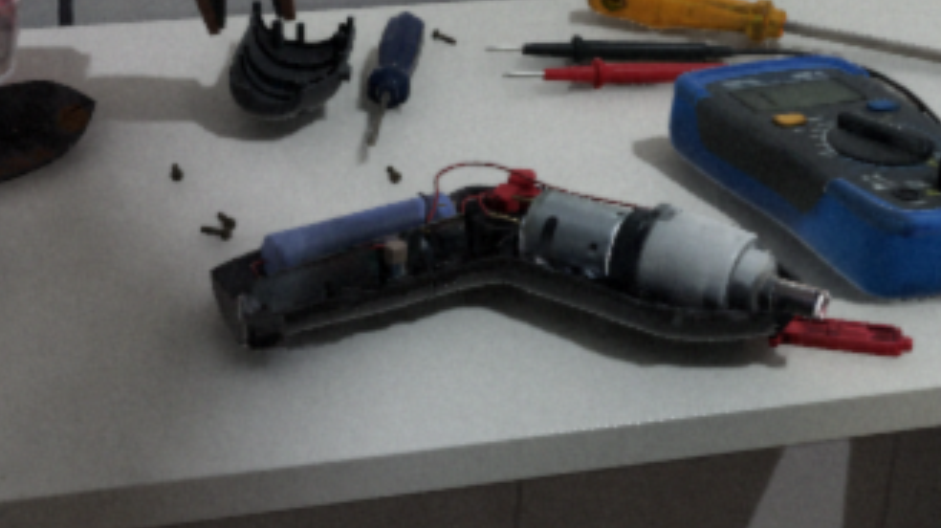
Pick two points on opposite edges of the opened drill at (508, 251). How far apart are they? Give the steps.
True size ~ 16.5 cm
Edge pixels: (238, 257), (762, 247)
Size in the image = sqrt((762 - 238)**2 + (257 - 247)**2) = 524 px
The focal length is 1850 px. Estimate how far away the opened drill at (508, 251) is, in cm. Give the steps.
Depth = focal length * true size / size in the image = 1850 * 16.5 / 524 = 58.3 cm
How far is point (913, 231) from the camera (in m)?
0.595
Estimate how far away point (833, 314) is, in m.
0.602
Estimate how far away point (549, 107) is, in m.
0.765
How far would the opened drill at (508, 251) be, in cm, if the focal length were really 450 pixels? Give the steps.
Depth = focal length * true size / size in the image = 450 * 16.5 / 524 = 14.2 cm
